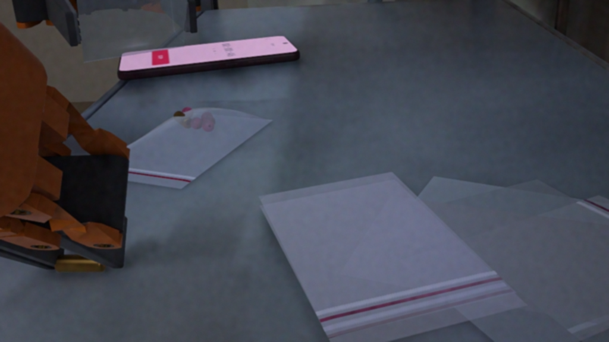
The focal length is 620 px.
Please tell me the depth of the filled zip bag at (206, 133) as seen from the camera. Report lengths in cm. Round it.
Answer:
Approximately 37 cm.
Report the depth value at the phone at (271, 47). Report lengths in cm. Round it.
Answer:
Approximately 56 cm.
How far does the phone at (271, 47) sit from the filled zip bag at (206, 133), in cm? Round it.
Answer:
Approximately 21 cm.
